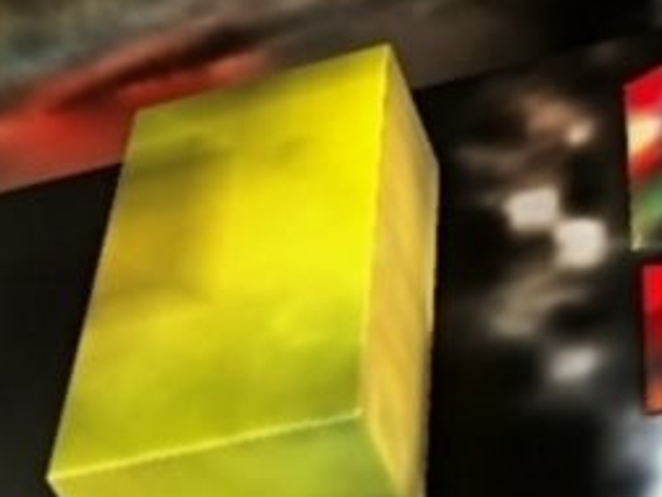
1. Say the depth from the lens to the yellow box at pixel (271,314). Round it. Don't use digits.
Fifty-three centimetres
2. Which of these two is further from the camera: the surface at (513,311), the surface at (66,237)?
The surface at (66,237)
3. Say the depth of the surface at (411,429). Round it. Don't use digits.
Fifty-three centimetres
